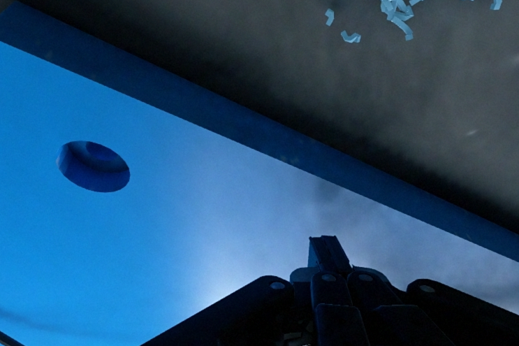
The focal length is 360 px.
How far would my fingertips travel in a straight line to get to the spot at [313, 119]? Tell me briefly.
My estimate: 2.5 inches.
